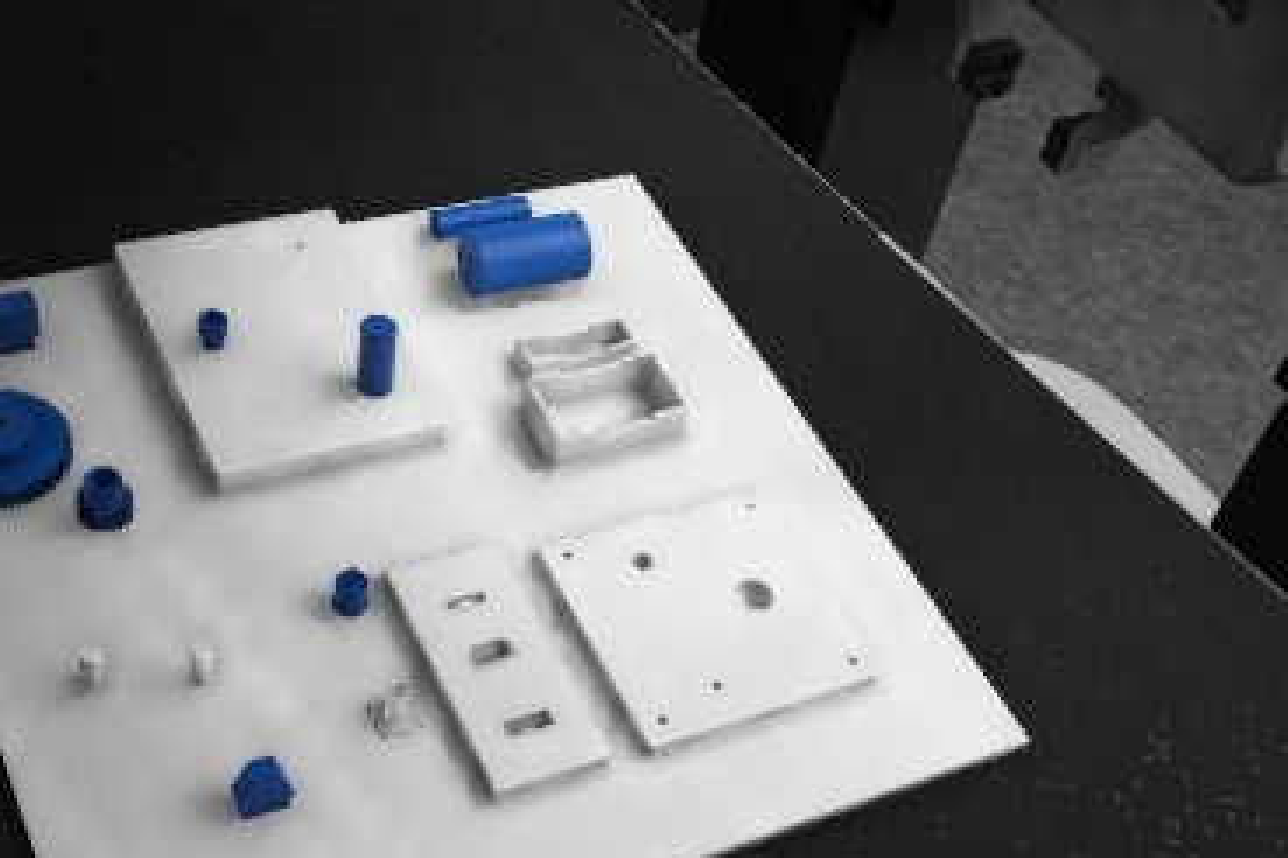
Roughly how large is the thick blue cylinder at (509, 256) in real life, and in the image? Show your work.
Physical size ≈ 6.4 cm
Endpoints: (459, 265), (591, 243)
Size in pixels = √((591 - 459)² + (265 - 243)²) = 134 px
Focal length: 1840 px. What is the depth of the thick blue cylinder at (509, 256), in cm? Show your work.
Distance = focal length · physical size / size in pixels = 1840 · 6.4 / 134 = 87.9 cm
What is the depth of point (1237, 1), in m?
0.51
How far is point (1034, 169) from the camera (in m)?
2.44
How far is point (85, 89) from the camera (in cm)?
93.8
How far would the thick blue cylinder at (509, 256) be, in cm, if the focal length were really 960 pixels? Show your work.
Distance = focal length · physical size / size in pixels = 960 · 6.4 / 134 = 45.9 cm
